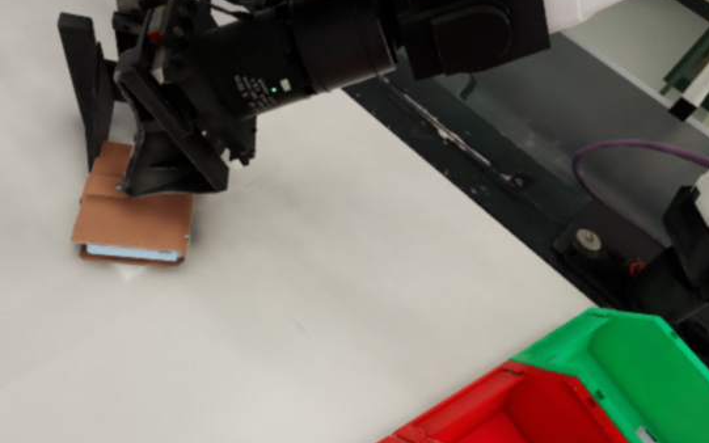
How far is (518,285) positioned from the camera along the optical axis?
515mm

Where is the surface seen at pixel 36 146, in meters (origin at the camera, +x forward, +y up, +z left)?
(0.447, 0.063, 0.266)

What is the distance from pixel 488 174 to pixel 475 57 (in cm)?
35.0

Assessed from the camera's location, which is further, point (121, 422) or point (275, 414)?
point (275, 414)

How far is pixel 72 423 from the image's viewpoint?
0.328 metres

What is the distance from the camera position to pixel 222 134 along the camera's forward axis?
12.74 inches

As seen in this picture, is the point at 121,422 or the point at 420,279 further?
the point at 420,279

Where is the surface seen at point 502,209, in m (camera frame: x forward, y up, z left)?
(0.580, 0.014, -0.165)

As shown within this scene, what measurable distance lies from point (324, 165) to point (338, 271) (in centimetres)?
12.8

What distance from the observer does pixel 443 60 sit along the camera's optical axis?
27.7cm

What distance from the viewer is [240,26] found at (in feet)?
1.006

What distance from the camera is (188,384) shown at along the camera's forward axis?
14.27 inches

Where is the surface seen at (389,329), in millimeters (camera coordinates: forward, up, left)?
(438, -90, -30)

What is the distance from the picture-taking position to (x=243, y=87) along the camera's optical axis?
0.309 metres

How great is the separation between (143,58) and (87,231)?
0.517 ft

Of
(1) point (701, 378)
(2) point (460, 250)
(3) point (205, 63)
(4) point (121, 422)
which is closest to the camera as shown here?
(3) point (205, 63)

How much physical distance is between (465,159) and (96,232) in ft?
1.318

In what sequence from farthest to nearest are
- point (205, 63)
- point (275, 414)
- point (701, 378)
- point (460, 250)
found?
point (460, 250), point (701, 378), point (275, 414), point (205, 63)

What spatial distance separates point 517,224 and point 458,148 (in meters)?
0.118

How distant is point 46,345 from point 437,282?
311 millimetres

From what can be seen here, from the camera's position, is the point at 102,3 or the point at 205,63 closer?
the point at 205,63

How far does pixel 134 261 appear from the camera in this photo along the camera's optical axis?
1.314 ft

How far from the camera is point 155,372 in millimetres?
361
